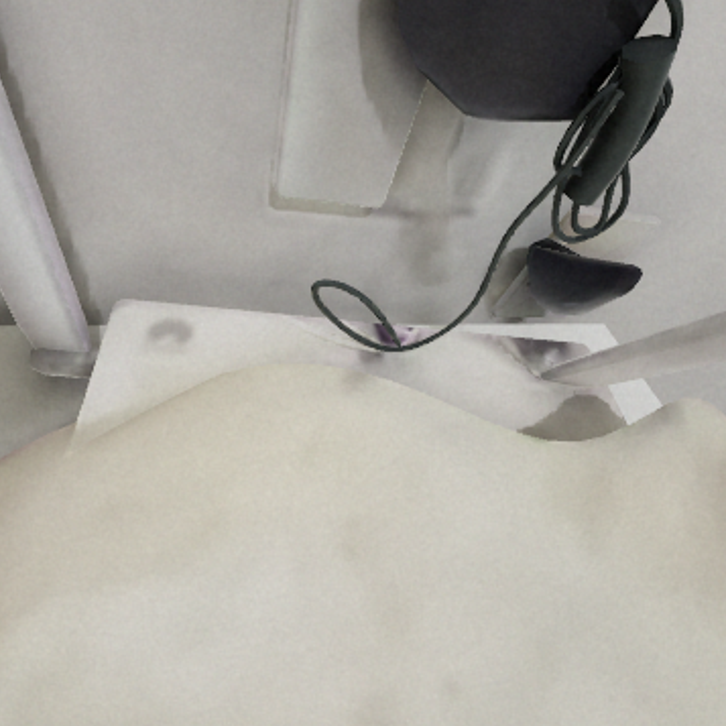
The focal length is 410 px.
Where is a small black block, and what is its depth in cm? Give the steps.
Pixel: (596, 285)
Endpoints: (526, 267), (618, 297)
Apparent size = √((618 - 526)² + (297 - 267)²) = 97 px
Physical size ≈ 4.1 cm
Depth = focal length · physical size / apparent size = 410 · 4.1 / 97 = 17.3 cm
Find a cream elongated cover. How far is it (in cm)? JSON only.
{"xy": [98, 688], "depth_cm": 7.6}
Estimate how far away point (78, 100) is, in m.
0.11
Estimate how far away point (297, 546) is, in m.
0.09
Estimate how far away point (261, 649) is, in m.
0.08
